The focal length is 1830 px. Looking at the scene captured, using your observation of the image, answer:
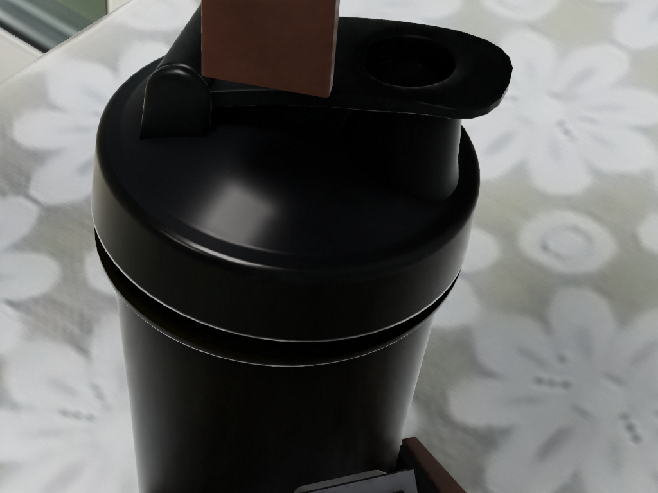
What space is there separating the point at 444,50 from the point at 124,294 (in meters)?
0.09

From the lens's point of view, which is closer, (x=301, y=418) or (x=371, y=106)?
(x=371, y=106)

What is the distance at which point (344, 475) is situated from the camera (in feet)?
1.50

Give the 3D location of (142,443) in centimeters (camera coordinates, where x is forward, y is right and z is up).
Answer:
(47.1, -4.8, -5.1)

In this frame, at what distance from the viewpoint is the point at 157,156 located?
40.8cm

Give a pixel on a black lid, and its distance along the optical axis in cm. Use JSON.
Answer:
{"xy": [243, 241], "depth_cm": 39.6}

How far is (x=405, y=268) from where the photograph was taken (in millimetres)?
403

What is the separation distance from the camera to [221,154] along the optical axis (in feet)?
1.33

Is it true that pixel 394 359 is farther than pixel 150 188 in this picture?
Yes

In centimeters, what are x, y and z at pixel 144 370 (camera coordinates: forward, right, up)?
(44.3, -4.5, -3.0)

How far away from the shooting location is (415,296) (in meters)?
0.41

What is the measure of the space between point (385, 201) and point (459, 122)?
24 mm

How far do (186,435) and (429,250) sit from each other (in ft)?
0.27

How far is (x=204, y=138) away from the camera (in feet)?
1.34

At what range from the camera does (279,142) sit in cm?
40.6

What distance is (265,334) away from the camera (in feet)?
1.32

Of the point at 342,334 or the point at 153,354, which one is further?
the point at 153,354
